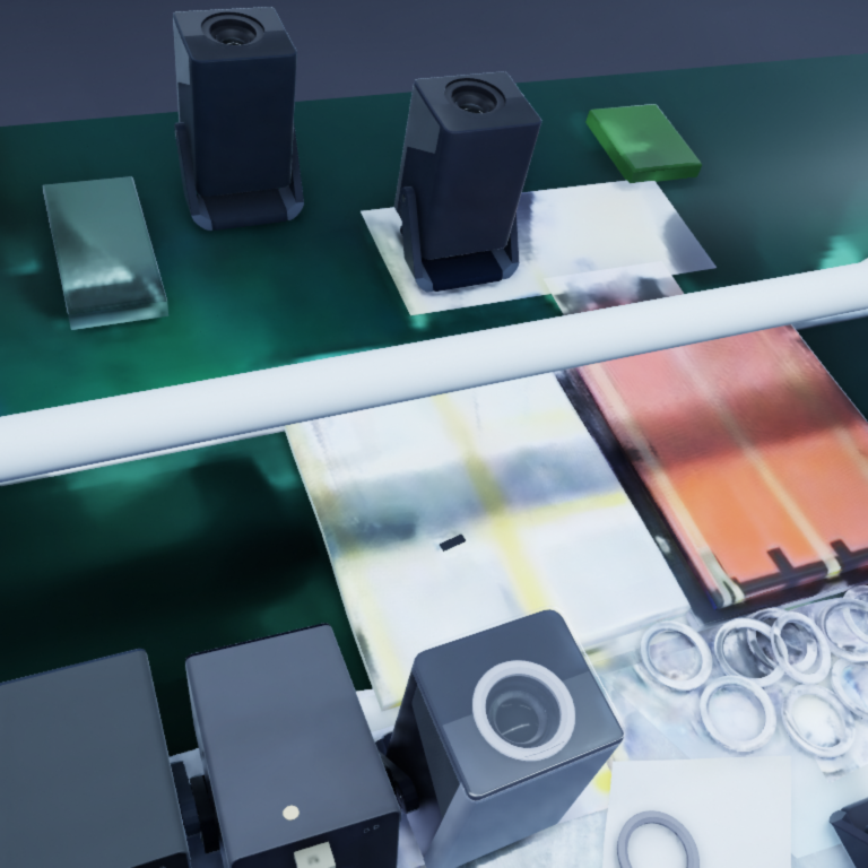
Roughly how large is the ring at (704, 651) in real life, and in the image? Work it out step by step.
True size ~ 8.5 cm
Opposite edges: (648, 628), (702, 683)
Size in pixels = sqrt((702 - 648)**2 + (683 - 628)**2) = 77 px
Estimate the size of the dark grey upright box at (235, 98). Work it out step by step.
True size ~ 30.1 cm
Opposite edges: (231, 9), (241, 226)
Size in pixels = sqrt((241 - 231)**2 + (226 - 9)**2) = 217 px
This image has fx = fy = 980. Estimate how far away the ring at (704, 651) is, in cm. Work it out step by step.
Distance from the camera = focal length * true size / size in pixels = 980 * 8.5 / 77 = 108.2 cm
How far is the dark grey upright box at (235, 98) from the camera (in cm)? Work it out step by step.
Distance from the camera = focal length * true size / size in pixels = 980 * 30.1 / 217 = 135.9 cm
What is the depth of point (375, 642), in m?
1.079
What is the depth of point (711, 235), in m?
1.647
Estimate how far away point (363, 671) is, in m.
1.083
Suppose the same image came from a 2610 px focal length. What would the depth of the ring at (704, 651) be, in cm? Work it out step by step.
Distance from the camera = focal length * true size / size in pixels = 2610 * 8.5 / 77 = 288.1 cm
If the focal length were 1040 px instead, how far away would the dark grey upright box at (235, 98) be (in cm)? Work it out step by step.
Distance from the camera = focal length * true size / size in pixels = 1040 * 30.1 / 217 = 144.3 cm
